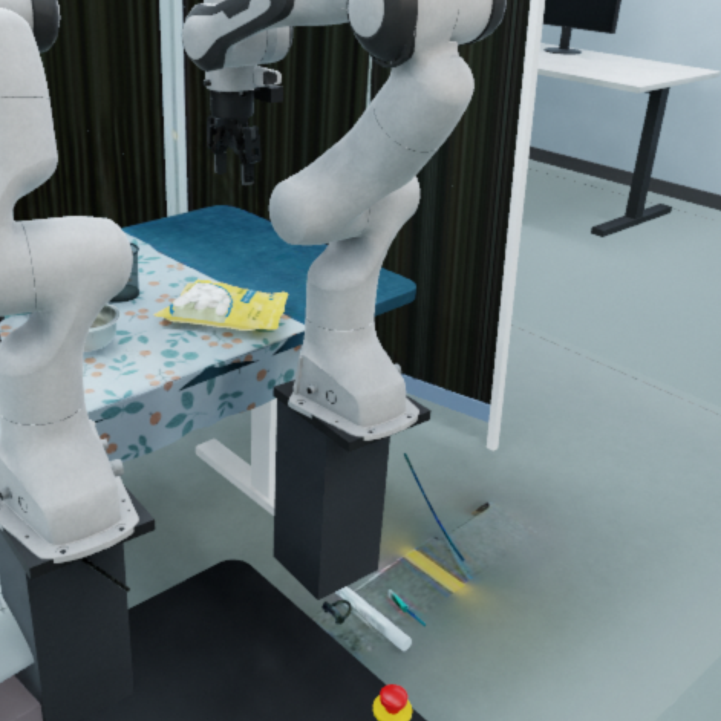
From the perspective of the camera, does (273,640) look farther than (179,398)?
Yes

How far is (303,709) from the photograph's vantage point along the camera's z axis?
1609 millimetres

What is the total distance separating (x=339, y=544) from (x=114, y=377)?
1.600ft

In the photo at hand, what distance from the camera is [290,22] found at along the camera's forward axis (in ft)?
4.00

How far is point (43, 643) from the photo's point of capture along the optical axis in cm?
120.6

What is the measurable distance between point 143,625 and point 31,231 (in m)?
1.01

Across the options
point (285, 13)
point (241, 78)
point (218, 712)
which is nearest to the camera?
point (285, 13)

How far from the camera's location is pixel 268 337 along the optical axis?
1670 millimetres

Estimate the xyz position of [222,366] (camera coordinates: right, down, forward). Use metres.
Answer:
(-0.250, 0.011, 1.582)

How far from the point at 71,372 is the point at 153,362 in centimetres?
47.4

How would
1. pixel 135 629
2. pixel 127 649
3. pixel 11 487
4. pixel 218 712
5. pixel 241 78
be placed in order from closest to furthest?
pixel 11 487 → pixel 127 649 → pixel 241 78 → pixel 218 712 → pixel 135 629

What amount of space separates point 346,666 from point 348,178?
0.97 m

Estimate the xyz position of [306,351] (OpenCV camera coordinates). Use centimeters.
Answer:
(-8.6, -1.5, 141.0)

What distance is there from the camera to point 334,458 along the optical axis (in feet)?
4.75

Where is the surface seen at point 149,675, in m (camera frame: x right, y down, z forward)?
(-0.396, 0.590, 1.643)

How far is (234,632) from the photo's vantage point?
5.757 ft

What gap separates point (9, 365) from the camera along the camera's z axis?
1.05m

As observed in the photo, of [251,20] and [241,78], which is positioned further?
[241,78]

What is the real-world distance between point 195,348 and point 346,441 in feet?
1.36

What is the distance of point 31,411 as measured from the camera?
1.07m

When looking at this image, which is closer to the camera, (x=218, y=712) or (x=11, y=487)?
(x=11, y=487)

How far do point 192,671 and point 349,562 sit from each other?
380 millimetres

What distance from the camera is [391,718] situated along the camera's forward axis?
136.3cm
